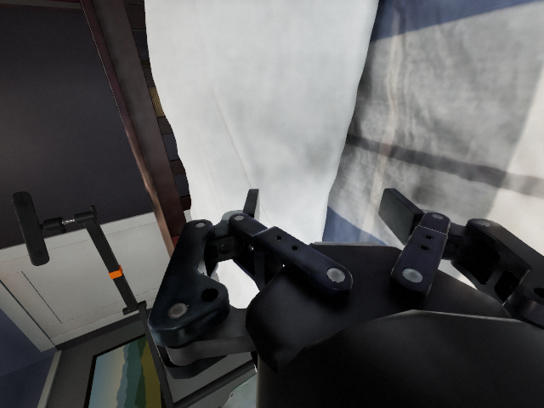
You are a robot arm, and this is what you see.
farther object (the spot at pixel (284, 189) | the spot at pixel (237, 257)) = The spot at pixel (284, 189)
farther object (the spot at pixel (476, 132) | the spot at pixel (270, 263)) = The spot at pixel (476, 132)
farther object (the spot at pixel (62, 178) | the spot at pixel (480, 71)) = The spot at pixel (62, 178)
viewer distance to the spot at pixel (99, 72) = 139.1 centimetres
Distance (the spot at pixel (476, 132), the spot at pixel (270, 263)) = 13.9 centimetres
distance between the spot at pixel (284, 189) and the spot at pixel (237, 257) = 11.1 centimetres
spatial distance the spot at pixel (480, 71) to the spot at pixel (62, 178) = 206.8 centimetres
